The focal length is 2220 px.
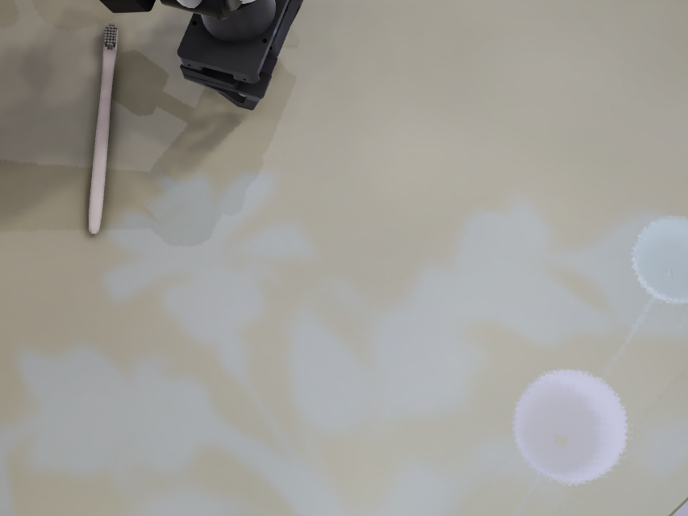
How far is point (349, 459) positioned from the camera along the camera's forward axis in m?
1.68

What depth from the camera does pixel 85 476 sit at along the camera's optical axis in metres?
1.66

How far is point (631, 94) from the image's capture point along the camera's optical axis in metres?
1.80

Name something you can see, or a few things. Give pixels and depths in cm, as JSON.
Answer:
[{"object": "toothbrush", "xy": [105, 100], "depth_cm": 175.3}]

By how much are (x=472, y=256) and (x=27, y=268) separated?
34.6 cm

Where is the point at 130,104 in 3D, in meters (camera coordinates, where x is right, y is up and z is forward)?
(-0.170, 0.122, 1.763)

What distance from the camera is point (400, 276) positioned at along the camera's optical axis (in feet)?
5.67

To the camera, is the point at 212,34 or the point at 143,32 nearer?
the point at 212,34

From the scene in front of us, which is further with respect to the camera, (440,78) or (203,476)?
(440,78)

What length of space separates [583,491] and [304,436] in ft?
0.71

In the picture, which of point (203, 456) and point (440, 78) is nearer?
point (203, 456)

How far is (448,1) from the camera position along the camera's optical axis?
1.81 metres

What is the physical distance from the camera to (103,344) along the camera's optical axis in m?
1.69

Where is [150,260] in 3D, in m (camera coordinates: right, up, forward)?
(-0.150, -0.002, 1.719)

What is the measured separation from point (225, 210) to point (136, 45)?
15.8 centimetres

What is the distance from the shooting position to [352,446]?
167.9 centimetres

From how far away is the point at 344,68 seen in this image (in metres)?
1.79

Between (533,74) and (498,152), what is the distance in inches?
3.00
